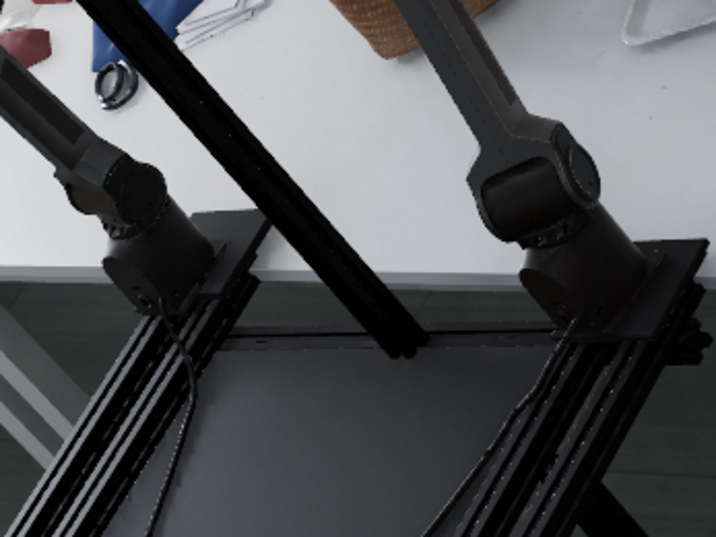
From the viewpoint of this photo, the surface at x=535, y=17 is 4.00m away.
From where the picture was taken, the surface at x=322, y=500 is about 3.67m away.
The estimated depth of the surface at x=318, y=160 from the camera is 4.06m.
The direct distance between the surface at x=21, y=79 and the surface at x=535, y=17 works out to 0.52m.
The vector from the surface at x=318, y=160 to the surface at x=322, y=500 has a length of 0.50m.
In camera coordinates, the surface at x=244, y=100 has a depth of 4.24m.
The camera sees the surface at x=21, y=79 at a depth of 3.85m.
